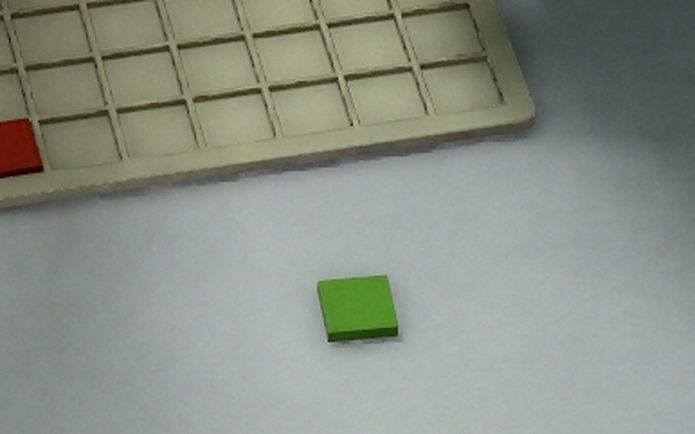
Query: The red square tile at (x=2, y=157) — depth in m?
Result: That's 1.53 m.
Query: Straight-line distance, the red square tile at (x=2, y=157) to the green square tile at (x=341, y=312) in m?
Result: About 0.14 m apart.
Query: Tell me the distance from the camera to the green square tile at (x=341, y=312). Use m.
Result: Somewhere near 1.49 m.
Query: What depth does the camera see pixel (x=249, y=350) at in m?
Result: Looks like 1.48 m.
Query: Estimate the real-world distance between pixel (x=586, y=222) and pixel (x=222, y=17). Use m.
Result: It comes to 0.17 m.
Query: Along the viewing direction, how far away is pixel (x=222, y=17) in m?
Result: Depth: 1.59 m.
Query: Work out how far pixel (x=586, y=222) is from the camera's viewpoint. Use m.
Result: The camera is 1.53 m from pixel (x=586, y=222).
